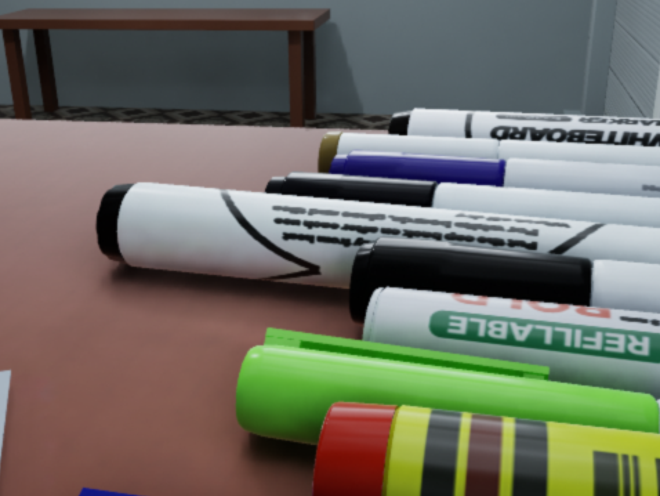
Where along the depth axis is the spot at (65, 388), counting from the camera? Answer in centimetres. Return JSON. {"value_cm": 12.2}
Tell me how far it is between the spot at (43, 442) and the spot at (97, 376). Answer in centimetres. Return JSON. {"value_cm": 1.7}
camera-to-spot at (638, 210) minus camera-to-spot at (40, 430)? Answer in centimetres. Return JSON. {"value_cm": 3.5}
Report the depth value at the spot at (499, 340). Answer in centimetres. Return JSON. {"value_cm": 11.0}
camera to the spot at (43, 442) distance pls
Answer in centimetres. Return JSON. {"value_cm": 11.0}
